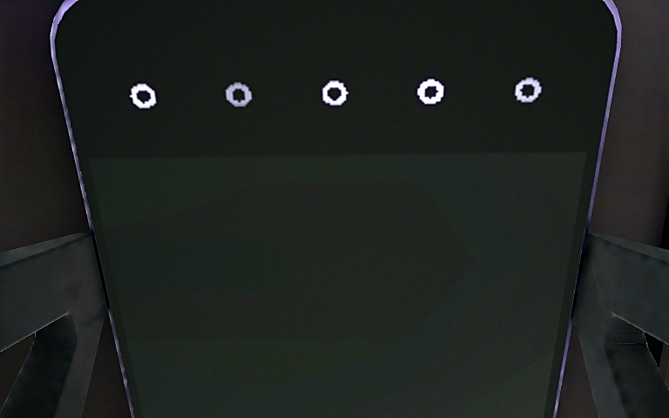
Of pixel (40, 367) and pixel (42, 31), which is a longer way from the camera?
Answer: Pixel (42, 31).
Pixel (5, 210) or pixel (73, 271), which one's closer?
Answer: Pixel (73, 271).
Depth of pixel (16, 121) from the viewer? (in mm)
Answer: Approximately 153 mm.
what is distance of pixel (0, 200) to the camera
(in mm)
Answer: Approximately 160 mm.
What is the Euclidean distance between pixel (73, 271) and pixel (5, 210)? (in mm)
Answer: Approximately 56 mm.
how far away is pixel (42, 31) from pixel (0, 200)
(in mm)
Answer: Approximately 37 mm.
